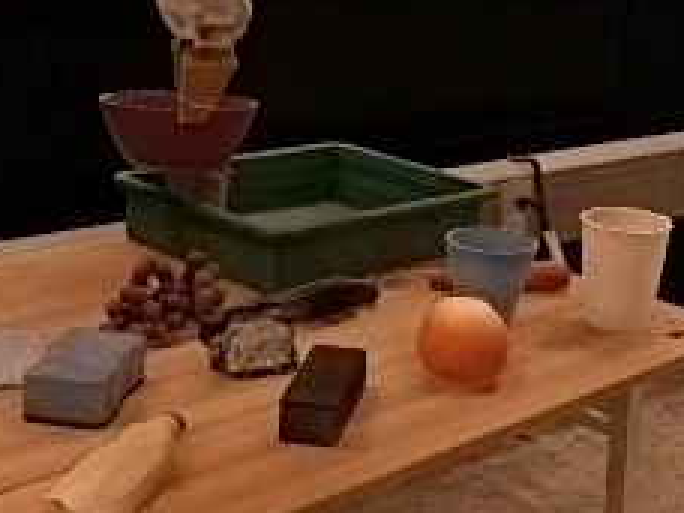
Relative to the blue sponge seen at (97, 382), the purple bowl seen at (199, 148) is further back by 0.32 metres.
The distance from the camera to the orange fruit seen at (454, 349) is 1.23 metres.
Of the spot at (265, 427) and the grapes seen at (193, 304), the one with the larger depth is the grapes seen at (193, 304).
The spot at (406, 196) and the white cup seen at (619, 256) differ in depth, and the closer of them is the white cup seen at (619, 256).
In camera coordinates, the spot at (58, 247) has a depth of 1.57 metres.
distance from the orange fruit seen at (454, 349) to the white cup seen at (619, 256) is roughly 0.23 metres
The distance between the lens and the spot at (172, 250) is 1.54 metres.
